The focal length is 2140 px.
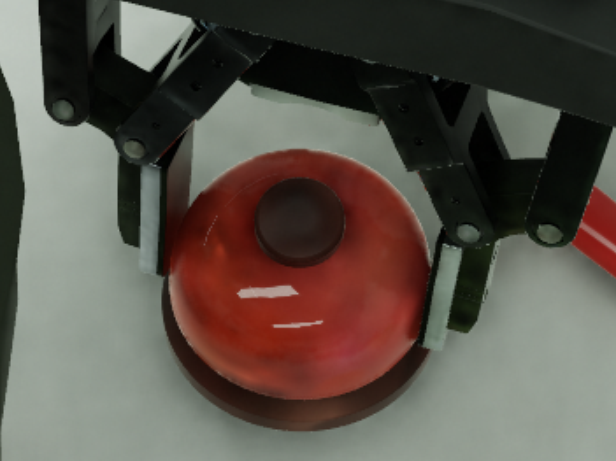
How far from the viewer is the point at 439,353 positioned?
573 mm

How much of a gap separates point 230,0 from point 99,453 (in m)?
0.208

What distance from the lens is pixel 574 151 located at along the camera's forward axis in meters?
0.477

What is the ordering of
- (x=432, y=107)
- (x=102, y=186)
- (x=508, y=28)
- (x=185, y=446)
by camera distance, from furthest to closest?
(x=102, y=186) → (x=185, y=446) → (x=432, y=107) → (x=508, y=28)

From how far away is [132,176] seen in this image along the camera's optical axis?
52.3 cm

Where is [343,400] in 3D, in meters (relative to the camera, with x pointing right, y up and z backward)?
(0.009, -0.042, -0.530)

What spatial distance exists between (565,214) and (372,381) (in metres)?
0.073

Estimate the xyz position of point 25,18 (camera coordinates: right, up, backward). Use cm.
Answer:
(-8.3, 6.3, -63.1)

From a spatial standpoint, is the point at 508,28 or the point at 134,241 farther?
the point at 134,241

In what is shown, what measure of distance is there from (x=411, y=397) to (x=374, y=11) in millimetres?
218

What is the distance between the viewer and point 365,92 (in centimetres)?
48.4

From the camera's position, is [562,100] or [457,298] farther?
[457,298]

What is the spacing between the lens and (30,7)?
24.94 inches

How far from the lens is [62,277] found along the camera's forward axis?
581mm

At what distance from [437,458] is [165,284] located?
0.084 meters

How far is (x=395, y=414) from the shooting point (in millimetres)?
561

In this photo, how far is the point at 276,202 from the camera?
20.32 inches
